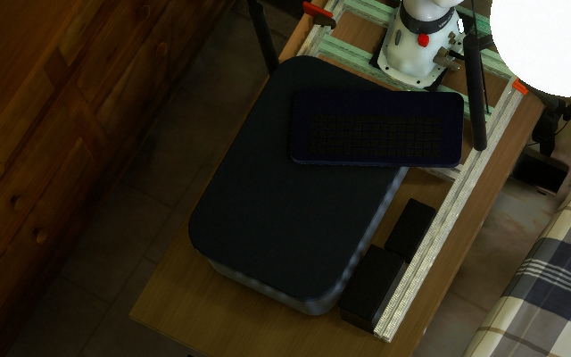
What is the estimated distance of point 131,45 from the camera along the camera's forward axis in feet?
16.951

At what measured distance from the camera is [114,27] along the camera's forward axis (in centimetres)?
501.7

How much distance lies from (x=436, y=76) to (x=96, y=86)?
3.080 feet

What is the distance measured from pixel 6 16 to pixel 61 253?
0.829 meters

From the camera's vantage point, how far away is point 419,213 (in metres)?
4.486

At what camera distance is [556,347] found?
14.428 ft

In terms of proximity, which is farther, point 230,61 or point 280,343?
point 230,61

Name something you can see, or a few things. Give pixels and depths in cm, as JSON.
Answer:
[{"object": "chest drawer", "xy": [28, 246], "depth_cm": 513.7}, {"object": "keyboard", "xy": [328, 128], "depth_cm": 440.4}, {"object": "dark grey box", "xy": [263, 241], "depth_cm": 434.9}]

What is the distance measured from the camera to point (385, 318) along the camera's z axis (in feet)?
14.474

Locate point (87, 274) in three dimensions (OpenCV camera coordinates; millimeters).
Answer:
(-520, 253, 5363)

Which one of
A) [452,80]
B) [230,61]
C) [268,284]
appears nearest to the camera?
[268,284]

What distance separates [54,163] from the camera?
507.1 cm

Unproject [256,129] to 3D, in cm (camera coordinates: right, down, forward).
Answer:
(-6.3, -10.6, 445.0)

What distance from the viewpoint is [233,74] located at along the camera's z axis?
5534 mm

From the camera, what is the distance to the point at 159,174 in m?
5.448

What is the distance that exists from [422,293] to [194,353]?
3.171ft

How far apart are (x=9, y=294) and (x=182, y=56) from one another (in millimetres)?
814

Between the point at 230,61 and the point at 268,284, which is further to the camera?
the point at 230,61
